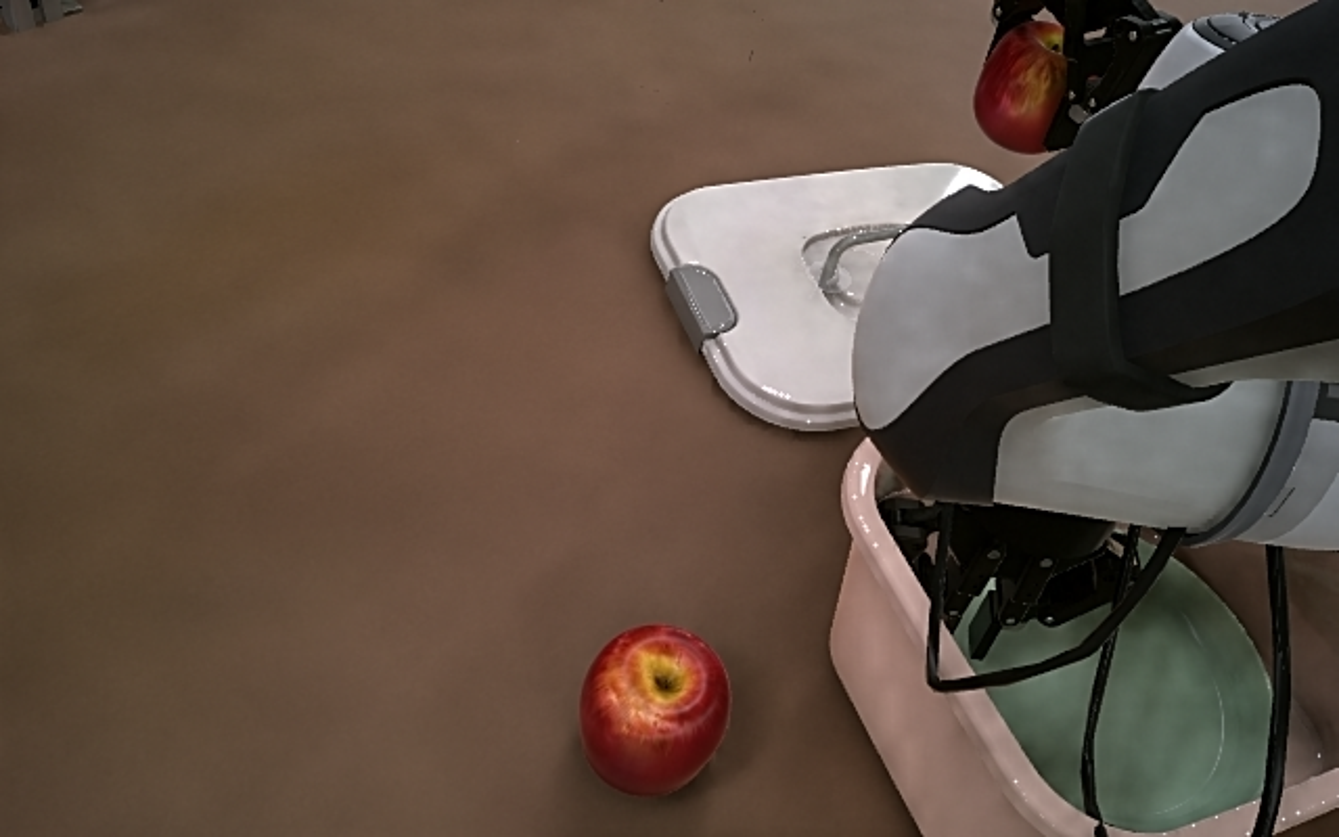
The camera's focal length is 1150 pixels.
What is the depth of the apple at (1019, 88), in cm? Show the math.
Real size ≈ 7.5 cm
Endpoints: (1003, 148), (1039, 20)
Size in pixels = √((1039 − 1003)² + (148 − 20)²) = 133 px
Distance = focal length × real size / size in pixels = 1150 × 7.5 / 133 = 64.8 cm
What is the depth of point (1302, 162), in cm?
19.3
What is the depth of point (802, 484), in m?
0.73
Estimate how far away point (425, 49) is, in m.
0.98
